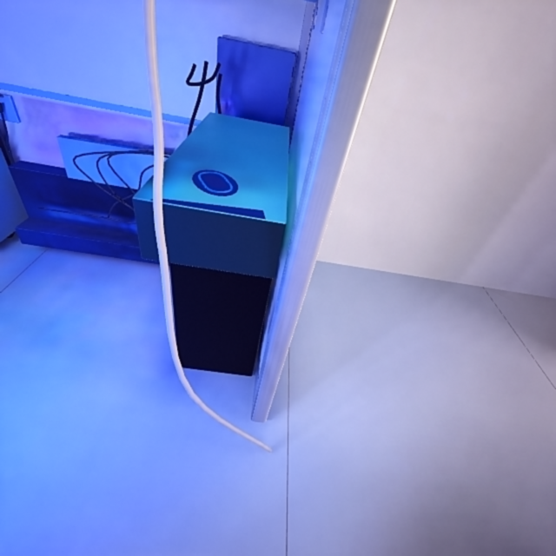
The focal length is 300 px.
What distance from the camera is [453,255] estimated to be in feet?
3.775

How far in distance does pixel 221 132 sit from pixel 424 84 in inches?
22.84

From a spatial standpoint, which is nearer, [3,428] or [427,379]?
[3,428]

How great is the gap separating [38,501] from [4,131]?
96.2 centimetres

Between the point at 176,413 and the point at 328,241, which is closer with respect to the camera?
the point at 176,413

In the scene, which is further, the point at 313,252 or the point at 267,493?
the point at 267,493

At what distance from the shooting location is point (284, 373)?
78.5cm

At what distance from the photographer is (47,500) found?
1.713 feet

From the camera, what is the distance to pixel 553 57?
757 mm

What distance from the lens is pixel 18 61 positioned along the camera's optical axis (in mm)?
770

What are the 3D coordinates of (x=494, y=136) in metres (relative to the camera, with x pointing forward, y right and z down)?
(0.879, 0.625, -0.407)

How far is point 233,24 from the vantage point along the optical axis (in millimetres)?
708

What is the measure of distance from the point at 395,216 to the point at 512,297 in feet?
2.070

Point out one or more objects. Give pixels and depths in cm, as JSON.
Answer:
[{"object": "box", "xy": [209, 215], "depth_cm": 37.9}]

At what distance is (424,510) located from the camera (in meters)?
0.606

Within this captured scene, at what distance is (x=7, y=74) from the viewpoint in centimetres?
78.9

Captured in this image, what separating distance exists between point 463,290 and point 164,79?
1.238 meters

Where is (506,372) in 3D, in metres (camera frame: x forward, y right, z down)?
(0.916, 0.686, 0.283)
